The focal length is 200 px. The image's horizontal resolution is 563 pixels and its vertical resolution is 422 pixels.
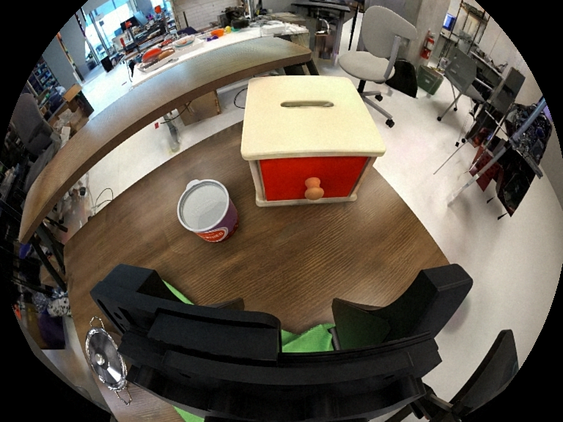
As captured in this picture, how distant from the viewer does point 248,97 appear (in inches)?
8.25

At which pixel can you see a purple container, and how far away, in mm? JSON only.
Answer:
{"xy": [220, 237], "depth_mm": 233}

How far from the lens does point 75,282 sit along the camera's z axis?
213 millimetres

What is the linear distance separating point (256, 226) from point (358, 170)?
0.476ft

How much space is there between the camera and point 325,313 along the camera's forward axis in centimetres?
20.9

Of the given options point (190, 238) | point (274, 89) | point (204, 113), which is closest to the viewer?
point (274, 89)

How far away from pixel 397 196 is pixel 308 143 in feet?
0.619

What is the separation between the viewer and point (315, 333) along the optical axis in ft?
0.624

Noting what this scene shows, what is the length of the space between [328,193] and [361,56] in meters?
1.508

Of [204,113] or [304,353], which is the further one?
[204,113]

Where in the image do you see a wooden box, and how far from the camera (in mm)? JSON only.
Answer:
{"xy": [341, 146], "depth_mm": 174}

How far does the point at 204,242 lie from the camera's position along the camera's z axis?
9.82 inches

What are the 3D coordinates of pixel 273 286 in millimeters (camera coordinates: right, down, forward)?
(-9, 91, 225)

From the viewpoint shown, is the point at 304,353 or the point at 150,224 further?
the point at 150,224

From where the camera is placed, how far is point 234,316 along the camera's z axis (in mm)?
37

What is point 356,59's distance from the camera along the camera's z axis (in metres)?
1.047

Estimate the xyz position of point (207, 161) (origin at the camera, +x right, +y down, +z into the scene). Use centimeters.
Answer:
(-12.3, -8.3, 30.8)

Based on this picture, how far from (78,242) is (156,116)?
321mm

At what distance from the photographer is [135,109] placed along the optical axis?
0.194m
